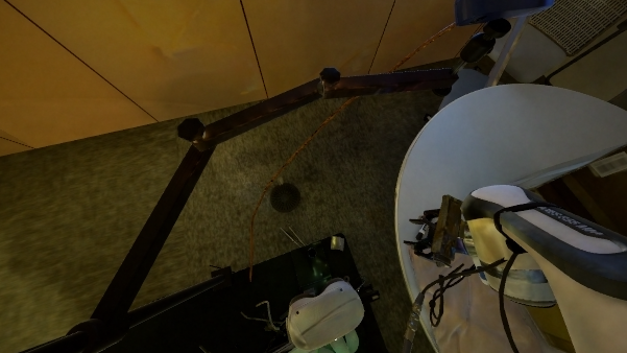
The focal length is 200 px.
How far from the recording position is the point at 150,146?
154.9 cm

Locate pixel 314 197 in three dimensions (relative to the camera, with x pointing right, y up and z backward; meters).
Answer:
(0.010, -0.151, -1.465)

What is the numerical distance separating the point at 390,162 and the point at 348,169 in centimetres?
33.4

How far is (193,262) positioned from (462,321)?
1.415 metres

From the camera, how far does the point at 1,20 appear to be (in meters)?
0.831

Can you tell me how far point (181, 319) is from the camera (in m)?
0.605

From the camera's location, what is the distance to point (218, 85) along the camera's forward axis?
4.716 ft

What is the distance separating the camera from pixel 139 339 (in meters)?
0.587

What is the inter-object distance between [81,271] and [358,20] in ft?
7.756

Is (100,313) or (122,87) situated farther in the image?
(122,87)

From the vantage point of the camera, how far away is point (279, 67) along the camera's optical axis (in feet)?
4.722

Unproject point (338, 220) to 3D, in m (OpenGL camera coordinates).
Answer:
(0.178, -0.307, -1.421)

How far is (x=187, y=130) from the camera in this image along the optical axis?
11.20 inches

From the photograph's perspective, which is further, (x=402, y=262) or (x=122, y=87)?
(x=122, y=87)

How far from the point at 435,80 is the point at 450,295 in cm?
66.5

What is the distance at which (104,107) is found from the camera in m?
1.348

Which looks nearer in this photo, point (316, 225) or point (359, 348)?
point (359, 348)

